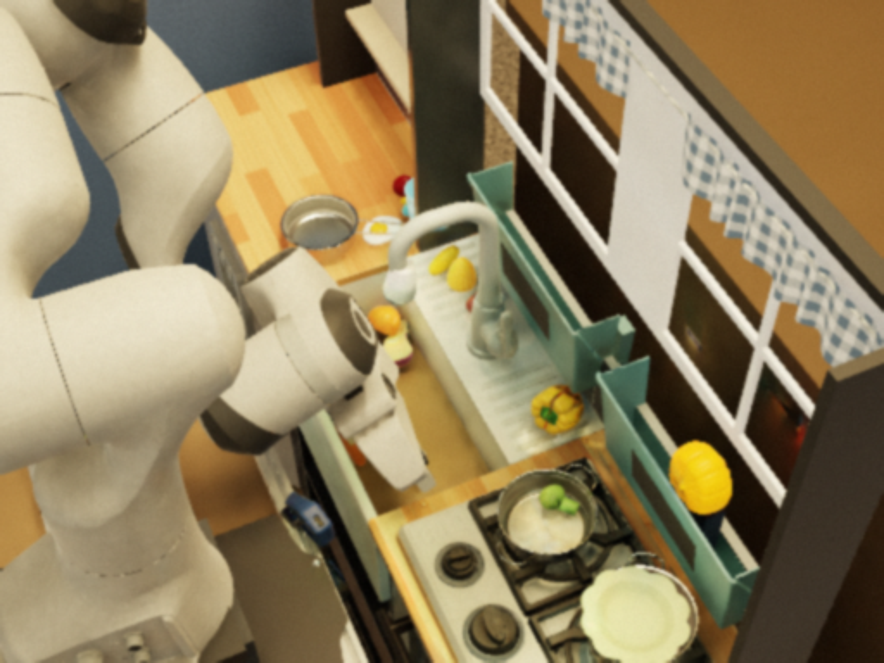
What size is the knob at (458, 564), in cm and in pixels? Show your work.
True size: about 3.6 cm
Edges: (447, 576), (473, 550)
Size in the image = sqrt((473 - 447)^2 + (576 - 550)^2) = 37 px
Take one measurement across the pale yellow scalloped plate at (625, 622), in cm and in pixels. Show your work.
True size: about 9.5 cm
Edges: (582, 614), (688, 614)
Size in the image = 688 - 582 = 106 px
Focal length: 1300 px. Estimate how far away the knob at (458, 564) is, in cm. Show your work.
Depth = focal length * true size / size in the image = 1300 * 3.6 / 37 = 126.5 cm
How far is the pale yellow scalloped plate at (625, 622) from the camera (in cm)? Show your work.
Depth = focal length * true size / size in the image = 1300 * 9.5 / 106 = 116.5 cm
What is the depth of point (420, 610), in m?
1.267
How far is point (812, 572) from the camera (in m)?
0.987
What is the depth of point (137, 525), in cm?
99.0
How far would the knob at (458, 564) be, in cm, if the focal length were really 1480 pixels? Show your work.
Depth = focal length * true size / size in the image = 1480 * 3.6 / 37 = 144.0 cm
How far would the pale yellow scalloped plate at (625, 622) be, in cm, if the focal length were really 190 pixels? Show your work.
Depth = focal length * true size / size in the image = 190 * 9.5 / 106 = 17.0 cm
